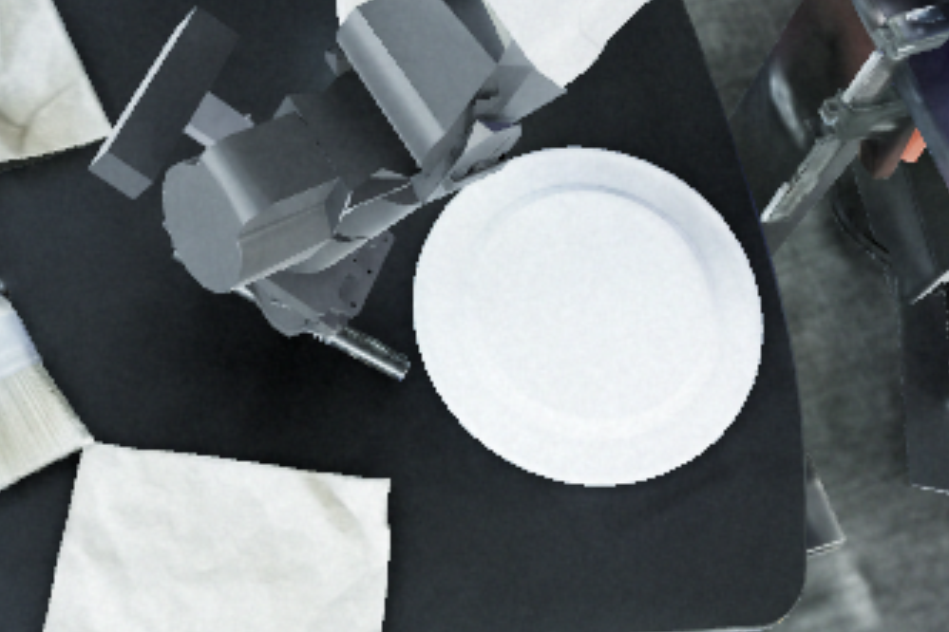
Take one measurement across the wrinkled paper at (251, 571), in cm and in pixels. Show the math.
Physical size ≈ 16.6 cm
Edge pixels: (59, 548), (384, 587)
Size in pixels = √((384 − 59)² + (587 − 548)²) = 327 px
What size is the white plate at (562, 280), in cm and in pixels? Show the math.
Physical size ≈ 19.2 cm
Edge pixels: (413, 316), (760, 316)
Size in pixels = 760 − 413 = 347 px
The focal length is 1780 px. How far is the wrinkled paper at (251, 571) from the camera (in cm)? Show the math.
Distance from the camera = focal length × physical size / size in pixels = 1780 × 16.6 / 327 = 90.4 cm
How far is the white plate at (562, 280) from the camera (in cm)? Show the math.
Distance from the camera = focal length × physical size / size in pixels = 1780 × 19.2 / 347 = 98.5 cm
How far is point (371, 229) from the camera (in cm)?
78.9
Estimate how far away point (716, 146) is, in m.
1.03
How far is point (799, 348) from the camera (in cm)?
171.2
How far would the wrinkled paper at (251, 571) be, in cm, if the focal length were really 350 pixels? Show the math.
Distance from the camera = focal length × physical size / size in pixels = 350 × 16.6 / 327 = 17.8 cm
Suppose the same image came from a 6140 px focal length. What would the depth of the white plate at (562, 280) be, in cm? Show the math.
Distance from the camera = focal length × physical size / size in pixels = 6140 × 19.2 / 347 = 339.7 cm
